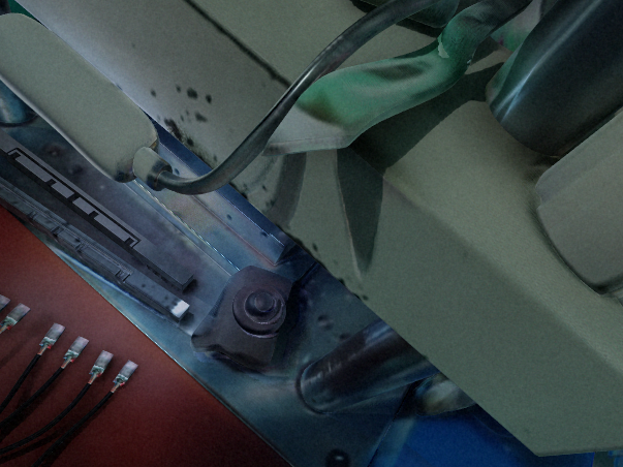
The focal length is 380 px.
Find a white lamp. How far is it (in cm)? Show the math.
Pixel: (34, 76)
Edge pixels: (52, 126), (101, 73)
Apparent size = √((101 - 52)² + (126 - 73)²) = 72 px
Physical size ≈ 2.7 cm
Depth = focal length · physical size / apparent size = 380 · 2.7 / 72 = 14.2 cm
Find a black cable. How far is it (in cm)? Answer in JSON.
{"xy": [23, 309], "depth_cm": 25.8}
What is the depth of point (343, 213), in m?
0.121
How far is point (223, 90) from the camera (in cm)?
11.8
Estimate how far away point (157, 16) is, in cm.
11.5
